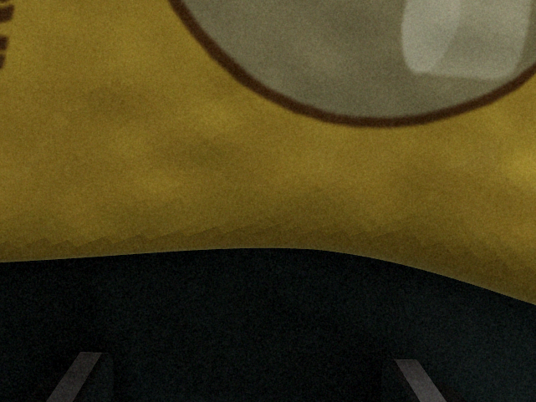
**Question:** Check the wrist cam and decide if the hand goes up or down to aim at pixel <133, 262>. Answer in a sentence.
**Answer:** Nudge it up.

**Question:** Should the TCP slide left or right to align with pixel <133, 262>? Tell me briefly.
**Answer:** Left, as far as I can tell.

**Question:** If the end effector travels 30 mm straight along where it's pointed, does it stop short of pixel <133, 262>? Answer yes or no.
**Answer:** no

